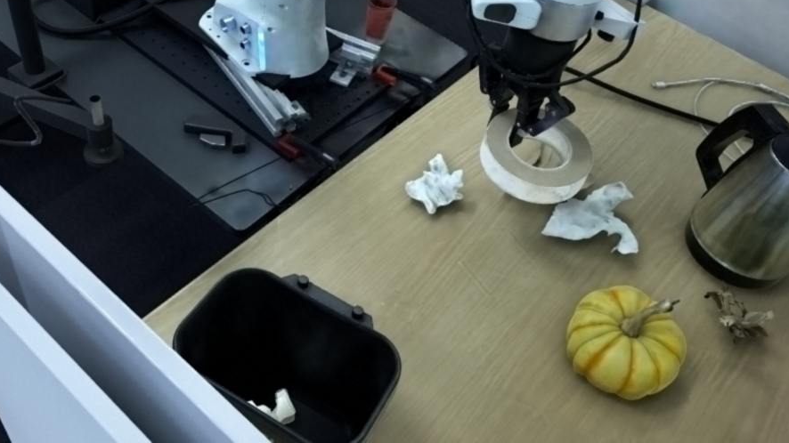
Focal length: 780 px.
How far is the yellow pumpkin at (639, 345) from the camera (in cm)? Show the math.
Actual size ~ 12.7 cm
Edges: (569, 325), (684, 358)
Size in pixels = sqrt((684 - 569)**2 + (358 - 325)**2) = 120 px
Depth = focal length * actual size / size in pixels = 780 * 12.7 / 120 = 82.5 cm
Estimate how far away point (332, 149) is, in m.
1.229
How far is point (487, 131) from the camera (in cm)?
92.5
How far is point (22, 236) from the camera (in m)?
0.422
